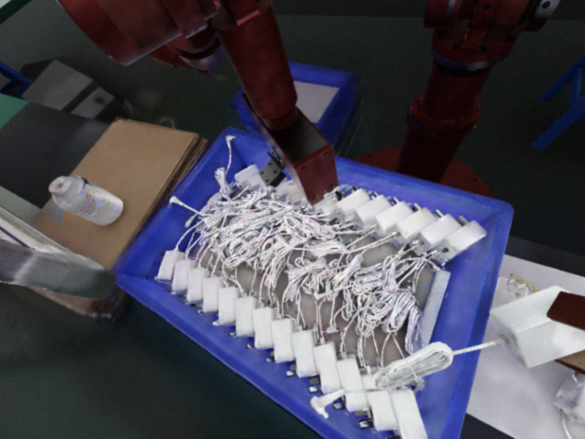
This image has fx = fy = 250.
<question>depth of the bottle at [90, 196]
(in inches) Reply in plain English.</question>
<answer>Its depth is about 18.0 in.</answer>
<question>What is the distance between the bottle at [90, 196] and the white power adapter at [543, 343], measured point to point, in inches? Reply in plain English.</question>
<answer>I get 24.6 in.</answer>
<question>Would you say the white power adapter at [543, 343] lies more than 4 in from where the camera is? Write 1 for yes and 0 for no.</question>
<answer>1</answer>
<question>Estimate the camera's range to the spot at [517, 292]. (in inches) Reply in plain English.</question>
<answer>Depth: 13.6 in.</answer>
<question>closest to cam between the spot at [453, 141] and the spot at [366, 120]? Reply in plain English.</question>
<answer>Closer: the spot at [453, 141]</answer>
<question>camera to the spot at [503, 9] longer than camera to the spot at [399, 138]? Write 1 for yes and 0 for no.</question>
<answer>0</answer>
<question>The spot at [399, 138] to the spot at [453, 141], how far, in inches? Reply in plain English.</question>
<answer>About 36.8 in, straight-line.</answer>
